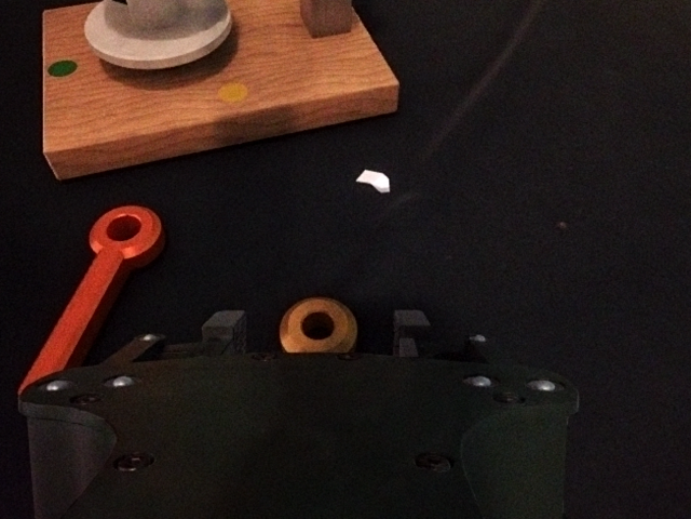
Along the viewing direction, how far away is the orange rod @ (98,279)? roughly 201 mm
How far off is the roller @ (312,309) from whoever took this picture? roughly 192 mm
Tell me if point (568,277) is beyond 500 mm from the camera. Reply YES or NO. NO
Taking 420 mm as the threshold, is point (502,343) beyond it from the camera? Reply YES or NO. NO
